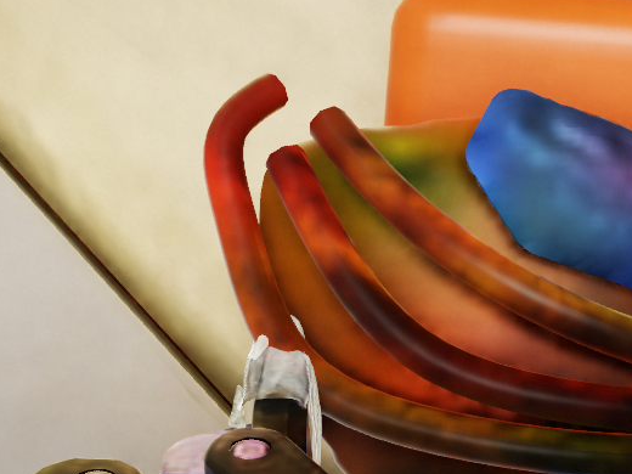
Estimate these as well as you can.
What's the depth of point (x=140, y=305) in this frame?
31.3 cm

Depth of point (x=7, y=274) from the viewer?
23.2 cm

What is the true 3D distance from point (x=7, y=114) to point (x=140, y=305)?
7.5 cm

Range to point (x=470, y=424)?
13.3 cm

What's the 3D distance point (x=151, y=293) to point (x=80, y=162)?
4.9 cm

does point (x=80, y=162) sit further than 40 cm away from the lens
no

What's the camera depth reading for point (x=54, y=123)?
30.3 cm

